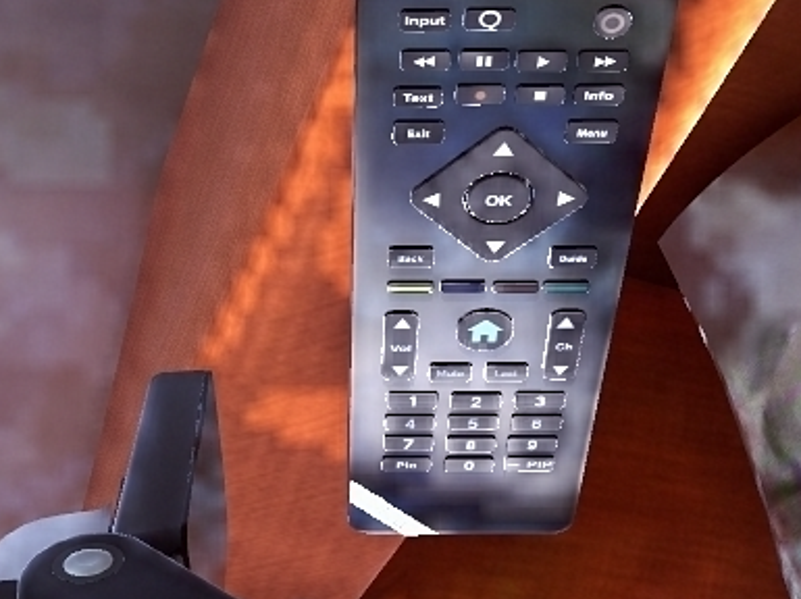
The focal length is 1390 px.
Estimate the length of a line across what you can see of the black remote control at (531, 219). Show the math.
Real span ≈ 5.4 cm
Endpoints: (351, 216), (634, 221)
Span in pixels = √((634 - 351)² + (221 - 216)²) = 283 px
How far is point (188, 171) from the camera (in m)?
0.601
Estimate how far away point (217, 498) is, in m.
0.151
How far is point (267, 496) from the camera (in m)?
0.369
